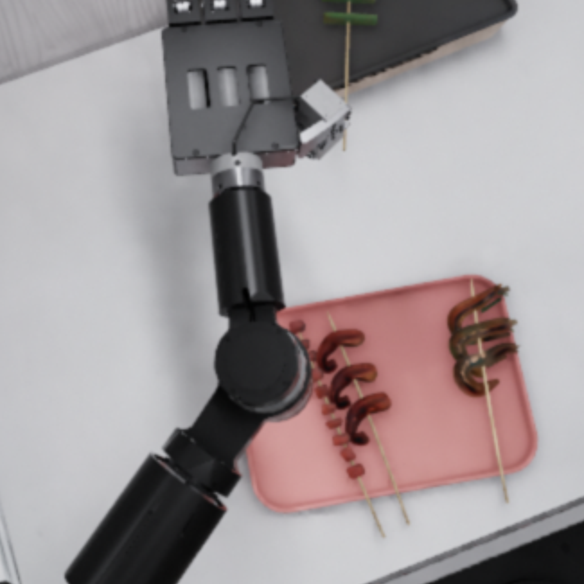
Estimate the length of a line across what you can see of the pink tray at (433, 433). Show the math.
Real span ≈ 21.5 cm
Edges: (384, 289), (420, 489)
Span in pixels = sqrt((420 - 384)^2 + (489 - 289)^2) = 203 px
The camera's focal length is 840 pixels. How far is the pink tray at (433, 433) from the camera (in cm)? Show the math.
Distance from the camera = focal length * real span / span in pixels = 840 * 21.5 / 203 = 89.0 cm
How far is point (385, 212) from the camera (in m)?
0.97
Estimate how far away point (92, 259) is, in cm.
97.5
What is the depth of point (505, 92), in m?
1.00
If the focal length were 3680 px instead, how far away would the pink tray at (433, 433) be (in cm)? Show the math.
Distance from the camera = focal length * real span / span in pixels = 3680 * 21.5 / 203 = 389.8 cm
